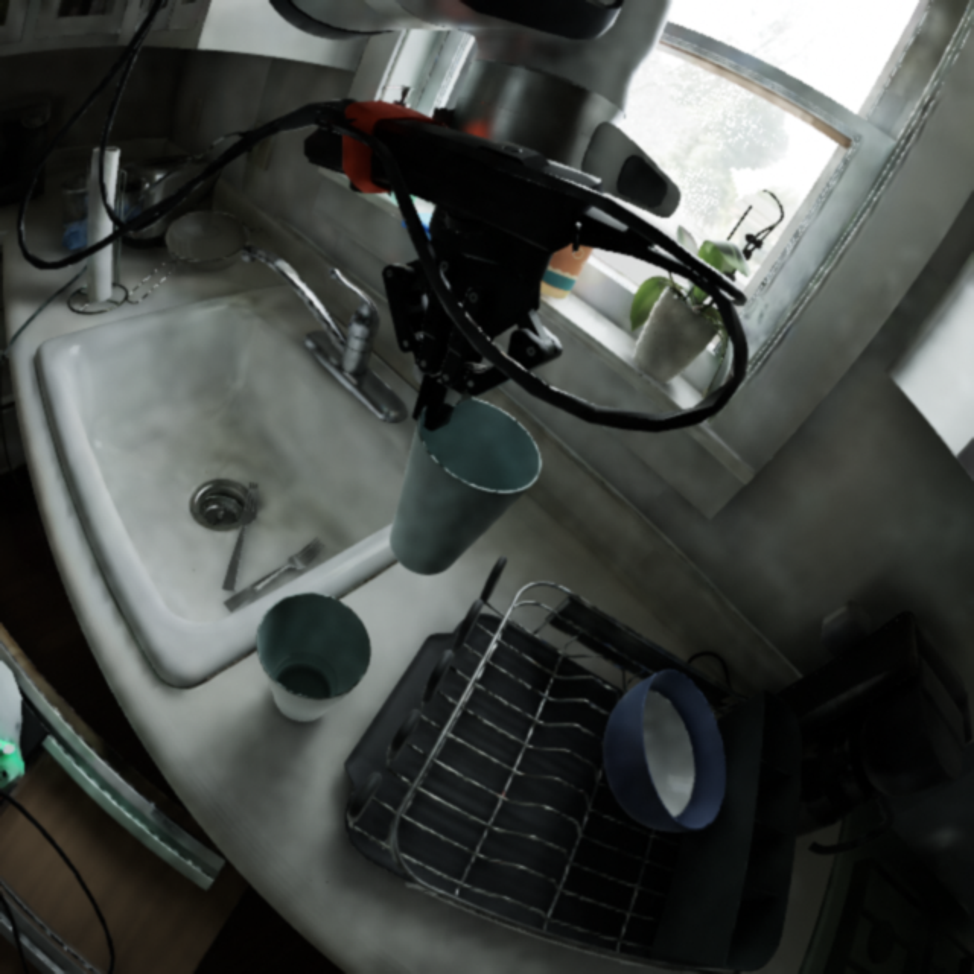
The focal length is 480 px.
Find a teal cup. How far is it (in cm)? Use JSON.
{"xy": [457, 481], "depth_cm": 28.4}
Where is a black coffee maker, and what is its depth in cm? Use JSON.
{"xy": [907, 751], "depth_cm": 29.7}
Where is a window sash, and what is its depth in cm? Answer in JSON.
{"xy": [831, 221], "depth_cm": 42.8}
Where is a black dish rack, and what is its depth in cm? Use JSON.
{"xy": [464, 798], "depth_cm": 38.7}
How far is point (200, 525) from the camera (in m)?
0.68
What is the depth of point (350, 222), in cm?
79.0
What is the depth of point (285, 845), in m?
0.31
